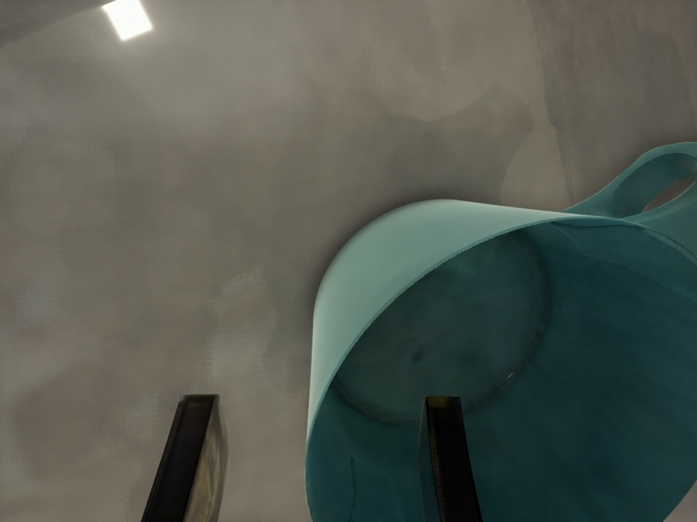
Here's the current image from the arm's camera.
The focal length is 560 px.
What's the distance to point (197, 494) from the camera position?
It's 0.099 meters away.
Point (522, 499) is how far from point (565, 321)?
The distance is about 0.052 meters.
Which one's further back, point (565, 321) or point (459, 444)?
Farther: point (565, 321)
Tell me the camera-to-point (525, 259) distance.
It's roughly 0.165 meters from the lens.
